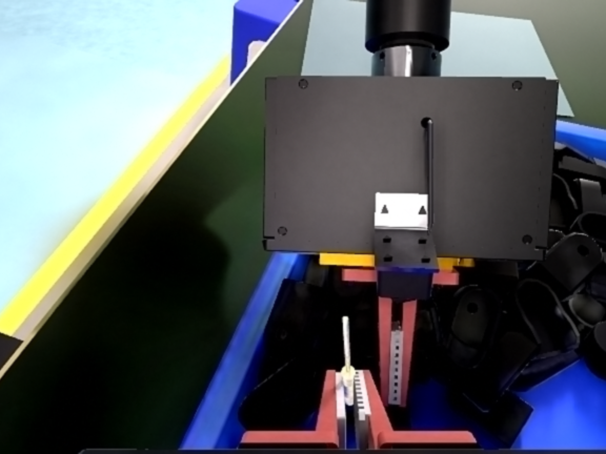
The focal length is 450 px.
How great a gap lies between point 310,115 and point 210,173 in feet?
0.64

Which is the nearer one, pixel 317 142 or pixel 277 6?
pixel 317 142

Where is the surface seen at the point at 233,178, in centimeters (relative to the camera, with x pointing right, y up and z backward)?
(-6.0, 4.2, -39.4)

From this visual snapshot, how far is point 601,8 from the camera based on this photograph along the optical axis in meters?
0.63

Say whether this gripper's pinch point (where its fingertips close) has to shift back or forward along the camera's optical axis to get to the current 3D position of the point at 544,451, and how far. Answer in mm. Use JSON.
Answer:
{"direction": "back", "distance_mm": 88}

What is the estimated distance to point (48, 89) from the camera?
169.8 cm

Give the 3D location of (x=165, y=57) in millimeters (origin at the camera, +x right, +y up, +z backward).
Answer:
(-554, 690, -1862)

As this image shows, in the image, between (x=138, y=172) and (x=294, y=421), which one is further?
(x=138, y=172)

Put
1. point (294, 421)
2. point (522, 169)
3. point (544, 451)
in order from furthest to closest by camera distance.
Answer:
point (294, 421), point (522, 169), point (544, 451)

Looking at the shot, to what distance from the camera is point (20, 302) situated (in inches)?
45.85

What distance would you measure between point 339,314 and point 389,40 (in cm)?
15.6

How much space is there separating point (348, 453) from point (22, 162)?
164.1 centimetres

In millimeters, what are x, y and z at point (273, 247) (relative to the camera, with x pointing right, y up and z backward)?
(-15, -10, -229)

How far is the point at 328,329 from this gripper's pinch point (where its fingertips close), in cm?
7.2

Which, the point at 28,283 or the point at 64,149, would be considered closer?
the point at 28,283

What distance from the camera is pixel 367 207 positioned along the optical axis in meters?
0.22

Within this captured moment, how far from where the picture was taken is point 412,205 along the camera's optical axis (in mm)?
215

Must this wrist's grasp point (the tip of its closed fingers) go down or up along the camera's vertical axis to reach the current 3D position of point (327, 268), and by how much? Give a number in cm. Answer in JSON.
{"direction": "up", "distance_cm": 4.6}

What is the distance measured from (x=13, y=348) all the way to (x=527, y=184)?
2.762ft

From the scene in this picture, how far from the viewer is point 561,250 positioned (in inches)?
10.68

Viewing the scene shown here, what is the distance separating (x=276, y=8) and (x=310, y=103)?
1103 mm

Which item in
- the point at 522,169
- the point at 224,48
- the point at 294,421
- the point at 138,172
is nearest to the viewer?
the point at 522,169

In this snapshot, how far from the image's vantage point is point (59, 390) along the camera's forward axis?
0.917 feet

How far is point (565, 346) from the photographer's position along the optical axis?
0.843 ft

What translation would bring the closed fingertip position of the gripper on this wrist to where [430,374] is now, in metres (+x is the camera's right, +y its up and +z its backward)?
(0.060, -0.021, -0.083)

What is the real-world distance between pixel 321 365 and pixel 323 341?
1.5 centimetres

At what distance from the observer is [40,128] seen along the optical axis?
1.56 metres
